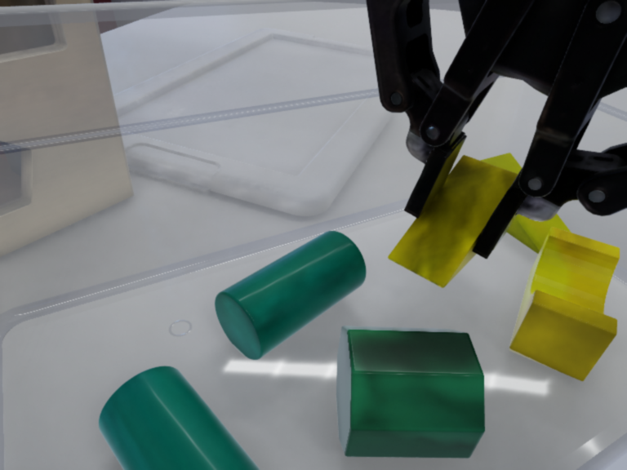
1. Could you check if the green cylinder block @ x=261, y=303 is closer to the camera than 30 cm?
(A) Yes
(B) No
A
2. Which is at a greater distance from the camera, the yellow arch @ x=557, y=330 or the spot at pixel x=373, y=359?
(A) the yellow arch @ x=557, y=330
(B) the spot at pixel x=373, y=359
A
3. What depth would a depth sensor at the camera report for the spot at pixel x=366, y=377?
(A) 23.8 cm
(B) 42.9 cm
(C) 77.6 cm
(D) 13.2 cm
D
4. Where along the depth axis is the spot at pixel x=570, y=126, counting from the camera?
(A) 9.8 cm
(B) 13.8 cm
B
